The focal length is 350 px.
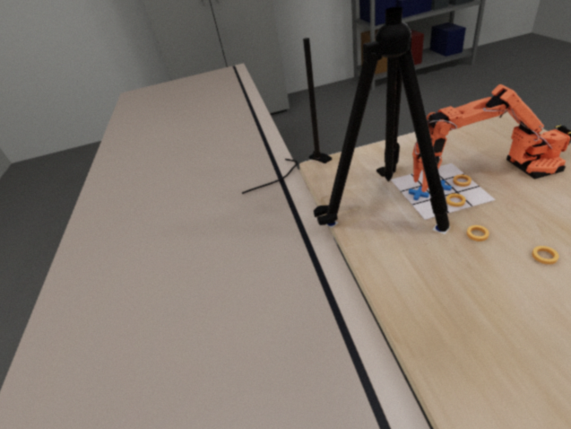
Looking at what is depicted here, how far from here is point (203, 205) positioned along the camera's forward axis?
1.055 metres

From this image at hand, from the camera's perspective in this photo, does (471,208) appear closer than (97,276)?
Yes

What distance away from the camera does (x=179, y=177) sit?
1.207 meters

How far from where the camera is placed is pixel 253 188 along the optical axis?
1.085 metres

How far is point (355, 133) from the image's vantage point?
0.719 metres

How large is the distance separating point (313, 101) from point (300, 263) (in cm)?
45.7

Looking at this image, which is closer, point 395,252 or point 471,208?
point 395,252

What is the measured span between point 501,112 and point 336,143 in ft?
6.173

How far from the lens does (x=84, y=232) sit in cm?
105.2

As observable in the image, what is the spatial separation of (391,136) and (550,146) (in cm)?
41.4

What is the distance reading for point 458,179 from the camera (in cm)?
90.7

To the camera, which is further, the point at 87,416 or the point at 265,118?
the point at 265,118

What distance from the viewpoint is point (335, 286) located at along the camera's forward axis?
75.1 cm

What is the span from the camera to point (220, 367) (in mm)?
654

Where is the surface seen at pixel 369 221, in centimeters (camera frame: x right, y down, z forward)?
(20.3, 1.6, 84.4)

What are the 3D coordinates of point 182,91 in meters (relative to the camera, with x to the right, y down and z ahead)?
(-0.554, -0.658, 1.888)

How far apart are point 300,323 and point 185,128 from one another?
1104 mm
